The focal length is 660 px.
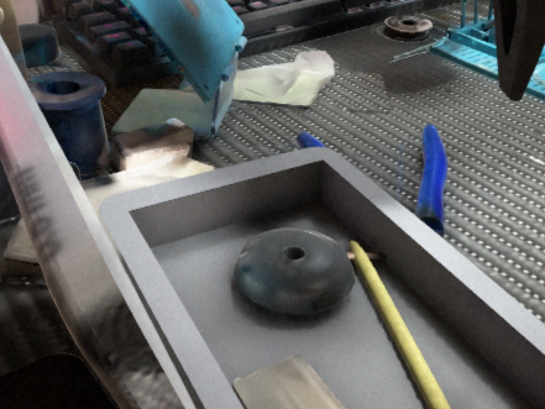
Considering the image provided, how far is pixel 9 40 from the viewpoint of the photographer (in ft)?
1.20

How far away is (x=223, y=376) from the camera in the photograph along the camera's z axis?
0.20 m

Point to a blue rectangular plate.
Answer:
[205, 26]

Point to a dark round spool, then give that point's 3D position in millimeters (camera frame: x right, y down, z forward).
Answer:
(288,260), at (6, 22, 262)

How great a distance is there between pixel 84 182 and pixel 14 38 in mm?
103

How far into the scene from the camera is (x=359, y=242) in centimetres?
29.3

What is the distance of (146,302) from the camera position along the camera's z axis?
230mm

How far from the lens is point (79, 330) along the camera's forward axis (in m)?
0.07

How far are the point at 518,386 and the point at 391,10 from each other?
39.3 cm

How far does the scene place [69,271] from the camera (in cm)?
7.6

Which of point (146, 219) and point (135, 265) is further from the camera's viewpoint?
point (146, 219)

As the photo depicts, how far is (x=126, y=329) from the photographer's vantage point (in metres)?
0.08

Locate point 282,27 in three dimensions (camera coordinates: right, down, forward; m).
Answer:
(0.007, -0.134, 0.500)

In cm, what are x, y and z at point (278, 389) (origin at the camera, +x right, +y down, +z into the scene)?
(0.2, 6.1, 21.9)

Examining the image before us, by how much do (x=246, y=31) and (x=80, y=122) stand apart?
0.18m

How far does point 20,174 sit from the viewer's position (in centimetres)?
9.3

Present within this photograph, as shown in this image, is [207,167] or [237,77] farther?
[237,77]

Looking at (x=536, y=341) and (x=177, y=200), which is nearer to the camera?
(x=536, y=341)

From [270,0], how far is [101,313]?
47.7 cm

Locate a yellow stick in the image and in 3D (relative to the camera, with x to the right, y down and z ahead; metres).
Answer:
(401, 341), at (0.046, 0.049, 0.239)

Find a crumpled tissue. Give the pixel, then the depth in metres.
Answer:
(277, 89), 0.431 metres
